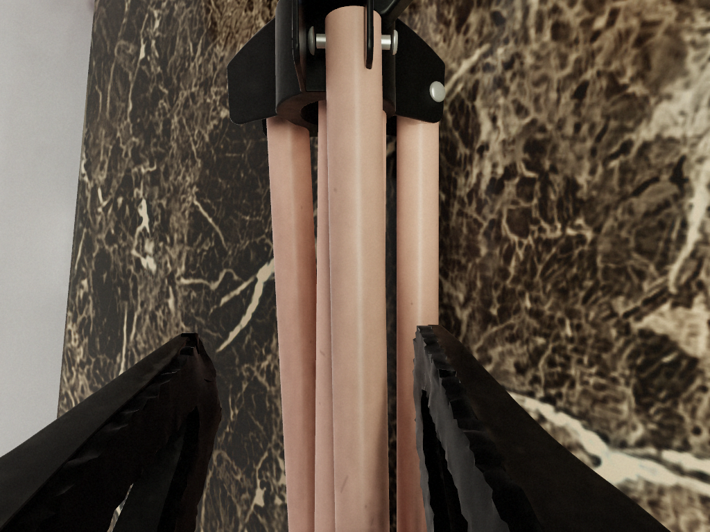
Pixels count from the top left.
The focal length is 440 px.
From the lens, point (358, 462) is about 9.7 centimeters away.
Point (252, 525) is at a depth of 19.9 centimeters.
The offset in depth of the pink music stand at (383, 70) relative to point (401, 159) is -2.2 centimeters.
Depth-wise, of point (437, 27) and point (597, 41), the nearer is point (597, 41).
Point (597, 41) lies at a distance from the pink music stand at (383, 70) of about 6.2 centimeters.
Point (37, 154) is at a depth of 31.7 centimeters.
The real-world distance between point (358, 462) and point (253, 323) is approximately 11.5 centimeters.
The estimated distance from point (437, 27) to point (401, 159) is 5.5 centimeters.
